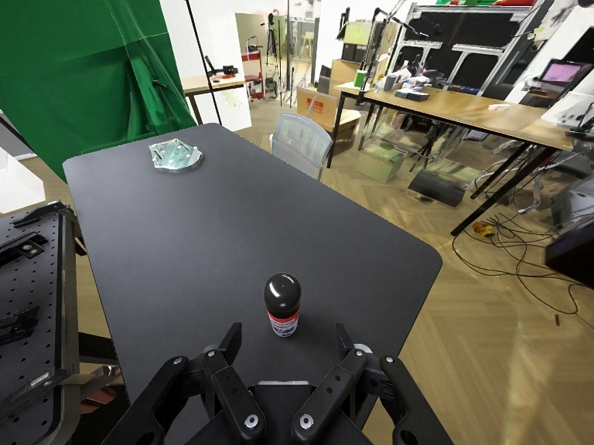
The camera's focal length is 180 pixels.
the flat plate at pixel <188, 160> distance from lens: 29.0 inches.
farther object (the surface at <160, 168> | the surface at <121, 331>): The surface at <160, 168>.
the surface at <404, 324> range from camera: 14.7 inches.
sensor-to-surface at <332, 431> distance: 3.0 inches.
